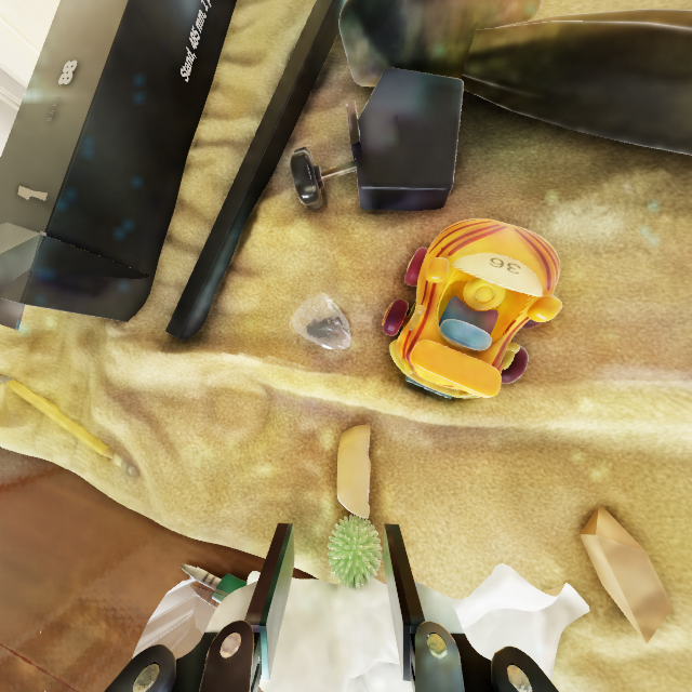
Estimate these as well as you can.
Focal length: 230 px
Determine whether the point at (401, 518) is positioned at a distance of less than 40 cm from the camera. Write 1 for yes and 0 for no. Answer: 1
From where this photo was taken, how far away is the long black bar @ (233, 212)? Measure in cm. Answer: Roughly 19 cm.
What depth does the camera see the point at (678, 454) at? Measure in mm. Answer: Roughly 151 mm.
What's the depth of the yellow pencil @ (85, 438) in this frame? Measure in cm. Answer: Roughly 21 cm.
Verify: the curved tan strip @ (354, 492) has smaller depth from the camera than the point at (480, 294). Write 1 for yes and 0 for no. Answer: 0
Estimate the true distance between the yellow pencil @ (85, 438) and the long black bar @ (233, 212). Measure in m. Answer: Roughly 0.25 m.
